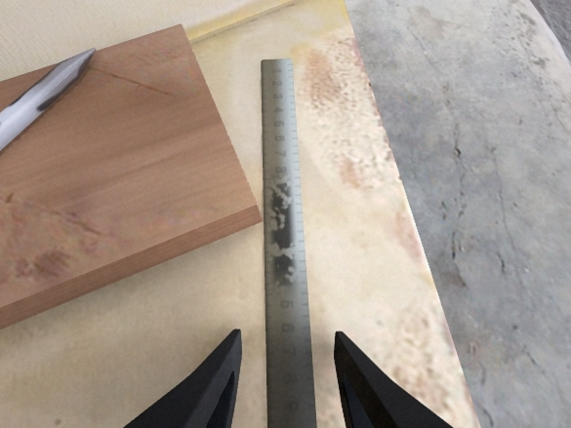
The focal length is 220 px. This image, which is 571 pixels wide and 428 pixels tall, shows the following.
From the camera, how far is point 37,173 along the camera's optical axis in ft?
0.288

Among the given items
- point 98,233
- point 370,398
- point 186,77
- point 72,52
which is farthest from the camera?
point 72,52

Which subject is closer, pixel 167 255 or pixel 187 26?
pixel 167 255

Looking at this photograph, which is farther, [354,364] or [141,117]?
[141,117]

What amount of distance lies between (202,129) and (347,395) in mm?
118

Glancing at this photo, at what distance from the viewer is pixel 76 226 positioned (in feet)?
0.270

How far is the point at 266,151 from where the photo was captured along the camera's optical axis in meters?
0.126

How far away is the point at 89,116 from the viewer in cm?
9.6

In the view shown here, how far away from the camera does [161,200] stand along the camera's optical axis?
0.282 feet

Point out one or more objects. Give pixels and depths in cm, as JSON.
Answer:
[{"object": "brown wooden block", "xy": [109, 177], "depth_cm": 8.8}, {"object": "grey metal ruler", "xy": [283, 173], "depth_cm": 12.3}]

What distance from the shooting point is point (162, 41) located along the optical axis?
108 millimetres

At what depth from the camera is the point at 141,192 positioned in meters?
0.087

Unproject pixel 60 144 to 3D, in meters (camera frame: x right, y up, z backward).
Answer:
(-0.099, 0.030, -0.092)

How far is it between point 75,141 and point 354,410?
0.500ft

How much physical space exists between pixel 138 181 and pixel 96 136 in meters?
0.031

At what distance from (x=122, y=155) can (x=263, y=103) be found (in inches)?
3.25

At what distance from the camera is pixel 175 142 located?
0.305ft

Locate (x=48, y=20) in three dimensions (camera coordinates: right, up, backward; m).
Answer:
(-0.131, 0.107, -0.115)
